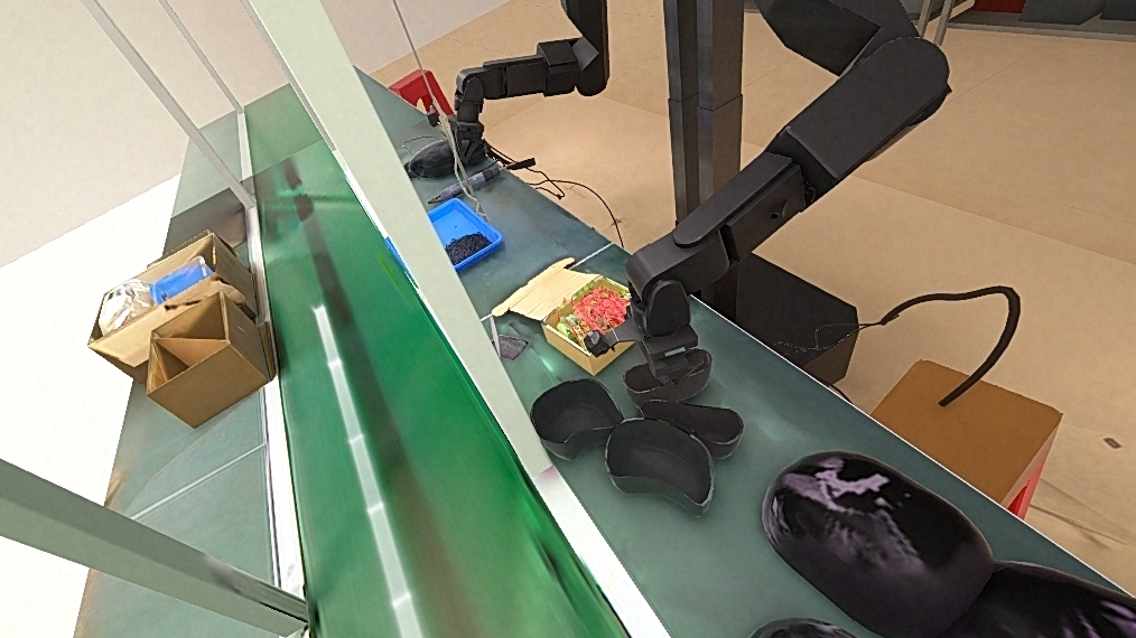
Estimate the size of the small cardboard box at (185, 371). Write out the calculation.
Real size ~ 33.2 cm
Edge pixels: (147, 396), (256, 327)
Size in pixels = sqrt((256 - 147)**2 + (396 - 327)**2) = 129 px
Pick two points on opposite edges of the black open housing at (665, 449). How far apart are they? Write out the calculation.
Real size ~ 10.1 cm
Edge pixels: (651, 493), (674, 424)
Size in pixels = sqrt((674 - 651)**2 + (493 - 424)**2) = 73 px
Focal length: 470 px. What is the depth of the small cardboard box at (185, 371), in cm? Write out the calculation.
Depth = focal length * real size / size in pixels = 470 * 33.2 / 129 = 121.0 cm
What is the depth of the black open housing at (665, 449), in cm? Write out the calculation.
Depth = focal length * real size / size in pixels = 470 * 10.1 / 73 = 65.0 cm
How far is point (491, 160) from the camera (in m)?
1.57
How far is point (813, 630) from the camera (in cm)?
45.2
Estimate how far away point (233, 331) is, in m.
1.14
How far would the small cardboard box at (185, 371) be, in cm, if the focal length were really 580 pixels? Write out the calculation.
Depth = focal length * real size / size in pixels = 580 * 33.2 / 129 = 149.3 cm
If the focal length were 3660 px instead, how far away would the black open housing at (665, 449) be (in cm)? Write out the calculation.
Depth = focal length * real size / size in pixels = 3660 * 10.1 / 73 = 506.4 cm
